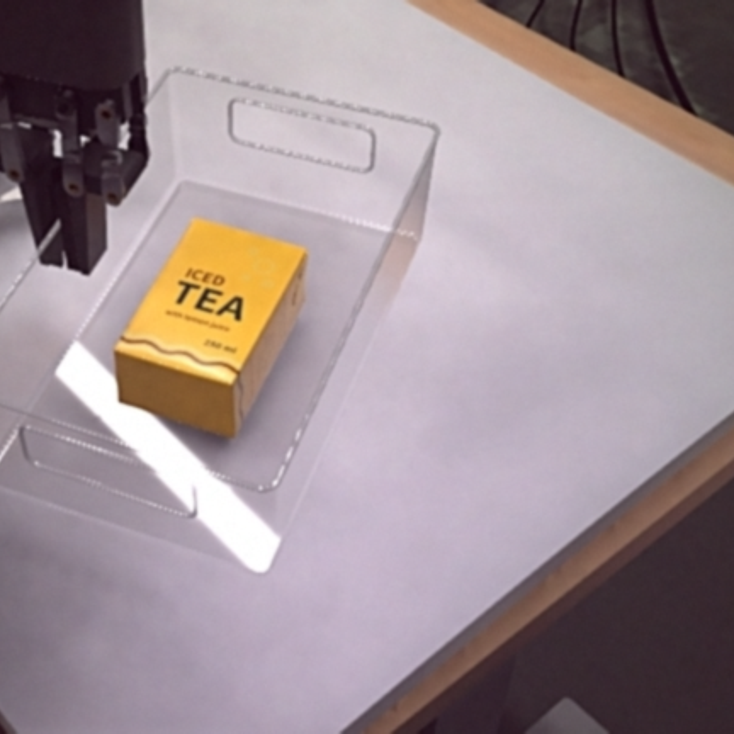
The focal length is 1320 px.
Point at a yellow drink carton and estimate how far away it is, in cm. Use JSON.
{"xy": [182, 345], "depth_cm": 62.9}
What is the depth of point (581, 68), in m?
0.89
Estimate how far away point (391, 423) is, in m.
0.66
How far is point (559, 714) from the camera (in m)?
1.22
